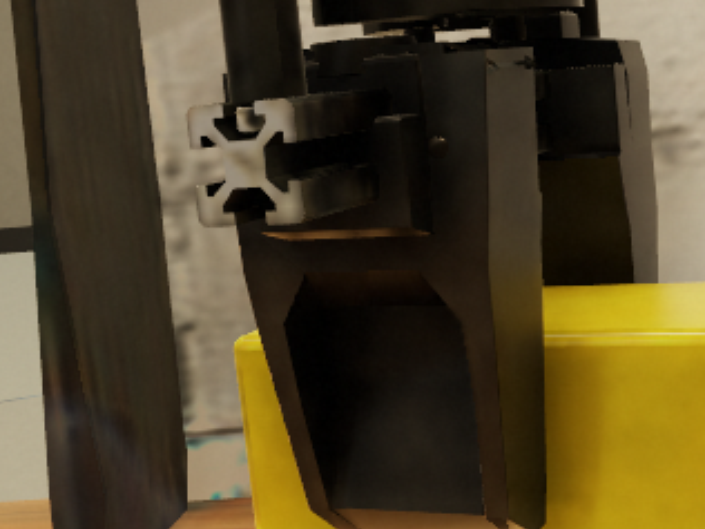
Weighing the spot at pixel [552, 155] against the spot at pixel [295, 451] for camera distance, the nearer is the spot at pixel [295, 451].
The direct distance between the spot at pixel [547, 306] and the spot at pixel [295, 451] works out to 35 mm.
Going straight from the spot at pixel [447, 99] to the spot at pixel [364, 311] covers 29 mm.
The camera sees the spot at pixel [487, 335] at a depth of 123 mm.
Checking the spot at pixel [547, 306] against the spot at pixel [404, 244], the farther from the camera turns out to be the spot at pixel [547, 306].
